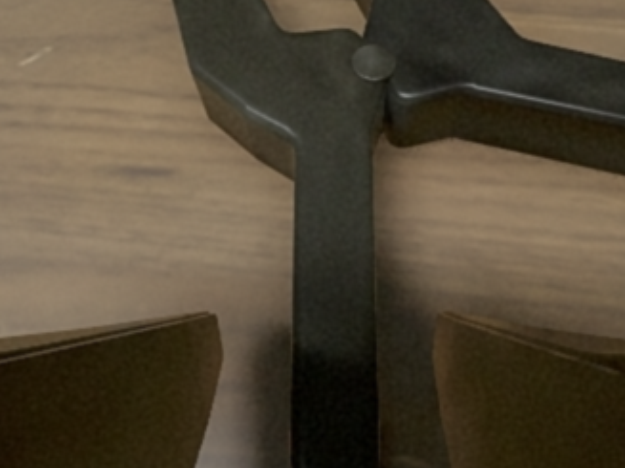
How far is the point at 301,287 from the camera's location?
108mm

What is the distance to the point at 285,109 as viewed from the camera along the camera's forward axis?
122mm

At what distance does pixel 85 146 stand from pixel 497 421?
0.392 ft

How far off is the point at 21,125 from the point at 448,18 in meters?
0.108

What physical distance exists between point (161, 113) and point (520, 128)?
0.290ft

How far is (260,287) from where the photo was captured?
5.21 inches

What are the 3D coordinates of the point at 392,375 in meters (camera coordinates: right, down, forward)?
(0.017, 0.029, 0.124)

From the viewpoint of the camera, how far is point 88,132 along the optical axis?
0.492 feet

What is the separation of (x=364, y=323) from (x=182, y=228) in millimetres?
54

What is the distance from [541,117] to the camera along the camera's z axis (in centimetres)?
12.4

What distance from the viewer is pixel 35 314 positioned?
0.437 feet

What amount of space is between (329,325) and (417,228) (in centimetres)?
4.1

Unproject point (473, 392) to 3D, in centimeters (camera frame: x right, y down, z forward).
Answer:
(2.1, 2.1, 7.8)

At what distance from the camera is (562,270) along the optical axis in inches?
5.10

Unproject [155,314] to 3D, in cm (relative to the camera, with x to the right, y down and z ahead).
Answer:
(-3.3, 1.7, 13.2)

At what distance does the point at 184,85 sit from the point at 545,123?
0.091 meters

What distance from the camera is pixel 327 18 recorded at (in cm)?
16.0

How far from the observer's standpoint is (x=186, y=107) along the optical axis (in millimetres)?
151
